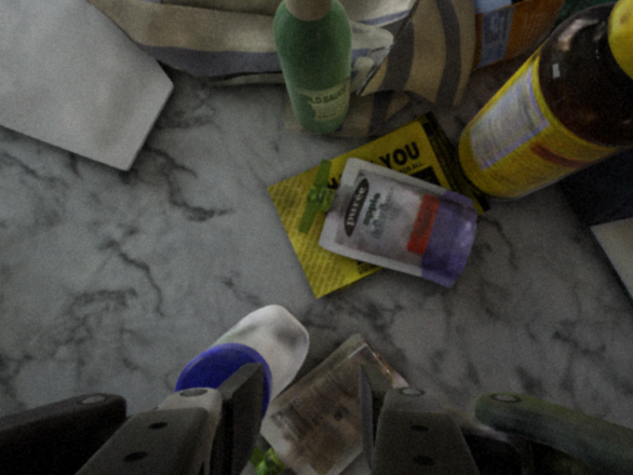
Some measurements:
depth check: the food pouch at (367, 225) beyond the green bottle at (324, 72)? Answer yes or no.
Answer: Yes.
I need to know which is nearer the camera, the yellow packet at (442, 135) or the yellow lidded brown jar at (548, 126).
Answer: The yellow lidded brown jar.
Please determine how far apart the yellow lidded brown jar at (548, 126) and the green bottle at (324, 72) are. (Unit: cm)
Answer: Approximately 13.3 centimetres.
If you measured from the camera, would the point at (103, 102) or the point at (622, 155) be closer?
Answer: The point at (622, 155).
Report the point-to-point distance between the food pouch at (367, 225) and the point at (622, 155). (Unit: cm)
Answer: Approximately 18.2 centimetres.
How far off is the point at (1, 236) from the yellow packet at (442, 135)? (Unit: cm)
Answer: Approximately 38.4 centimetres.
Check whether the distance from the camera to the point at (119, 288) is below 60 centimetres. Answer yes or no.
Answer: Yes.
